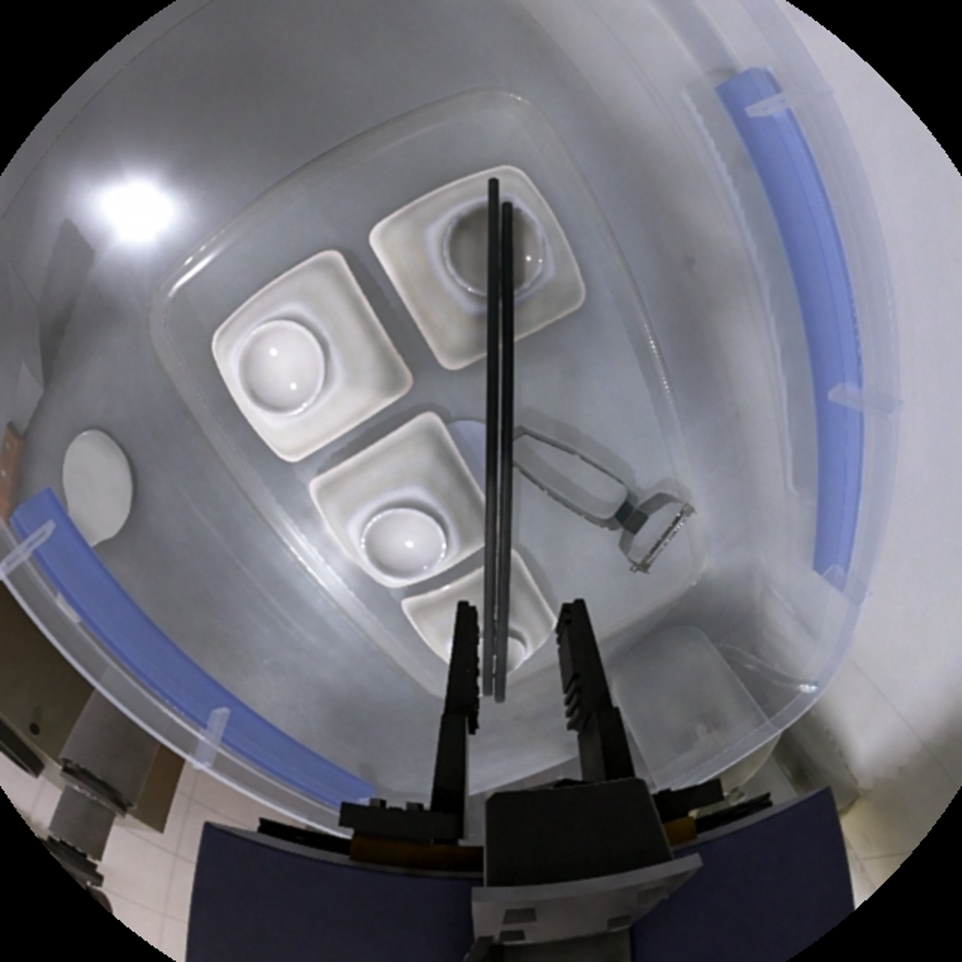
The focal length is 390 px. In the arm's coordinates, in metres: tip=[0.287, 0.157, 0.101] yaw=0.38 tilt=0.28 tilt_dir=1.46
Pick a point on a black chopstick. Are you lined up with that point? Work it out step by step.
Black chopstick: at (490, 592)
Spot straight below the gripper: (491, 529)
Gap right in the picture ≈ 0.000 m
Gap up in the picture ≈ -0.035 m
Picture right, in the arm's axes = (cos(yaw), sin(yaw)) = (cos(0.38), sin(0.38)) = (0.929, 0.371)
Picture up, in the arm's axes = (-sin(yaw), cos(yaw)) = (-0.371, 0.929)
Move = gap right × picture right + gap up × picture up = 0.000 × (0.929, 0.371) + (-0.035) × (-0.371, 0.929) = (0.013, -0.033) m
New position = tip + move = (0.287, 0.157) + (0.013, -0.033) = (0.300, 0.124) m
Length of the move = √(0.013² + (-0.033)²) = 0.035 m
Lined up (within 0.02 m)? 0.035 ≥ 0.02, so no
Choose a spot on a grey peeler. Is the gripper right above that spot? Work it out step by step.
Grey peeler: at (627, 520)
Spot straight below the gripper: (491, 529)
Gap right in the picture ≈ 0.087 m
Gap up in the picture ≈ -0.021 m, ignoring height (the point only appears above the landing spot because of the viewpoint)
Picture right, in the arm's axes = (cos(yaw), sin(yaw)) = (cos(0.38), sin(0.38)) = (0.929, 0.371)
Picture up, in the arm's axes = (-sin(yaw), cos(yaw)) = (-0.371, 0.929)
Move = gap right × picture right + gap up × picture up = 0.087 × (0.929, 0.371) + (-0.021) × (-0.371, 0.929) = (0.089, 0.013) m
New position = tip + move = (0.287, 0.157) + (0.089, 0.013) = (0.376, 0.170) m
Length of the move = √(0.089² + 0.013²) = 0.090 m
Lined up (within 0.02 m)? 0.090 ≥ 0.02, so no
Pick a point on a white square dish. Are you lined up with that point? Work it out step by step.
White square dish: at (320, 366)
Spot straight below the gripper: (491, 529)
Gap right in the picture ≈ -0.067 m
Gap up in the picture ≈ 0.073 m
Picture right, in the arm's axes = (cos(yaw), sin(yaw)) = (cos(0.38), sin(0.38)) = (0.929, 0.371)
Picture up, in the arm's axes = (-sin(yaw), cos(yaw)) = (-0.371, 0.929)
Move = gap right × picture right + gap up × picture up = -0.067 × (0.929, 0.371) + 0.073 × (-0.371, 0.929) = (-0.089, 0.043) m
New position = tip + move = (0.287, 0.157) + (-0.089, 0.043) = (0.198, 0.200) m
Length of the move = √((-0.089)² + 0.043²) = 0.099 m
Lined up (within 0.02 m)? 0.099 ≥ 0.02, so no
